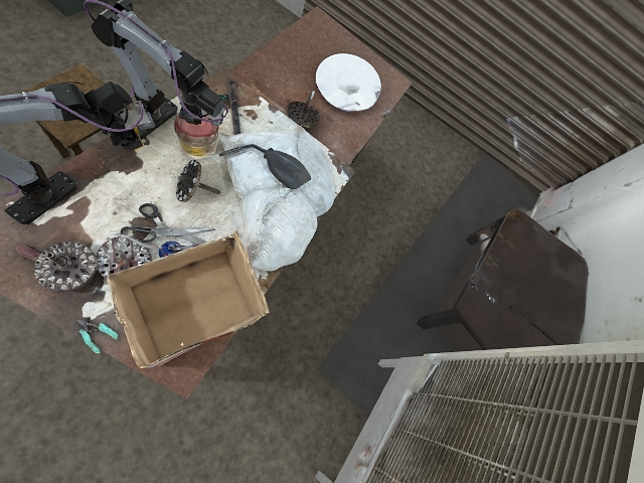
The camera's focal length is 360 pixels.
**Question:** need distance the scissors at pixel [163, 230] to the dark round disc at pixel [303, 111]
Options: 0.80 meters | 1.39 meters | 4.27 meters | 2.44 meters
**Answer:** 0.80 meters

**Question:** need distance the segmented disc at pixel [186, 178] to the spot at pixel [9, 246]
Options: 1.42 meters | 0.56 meters | 0.89 meters | 0.35 meters
**Answer:** 0.56 meters

**Question:** need distance the white round disc at pixel [349, 71] to the cardboard box at pixel [156, 318]
Options: 2.38 meters | 4.02 meters | 1.41 meters
**Answer:** 1.41 meters

**Question:** need distance the spot at pixel [277, 247] to the spot at pixel [151, 354]
Options: 0.26 meters | 0.07 meters | 0.52 meters | 0.14 meters
**Answer:** 0.52 meters

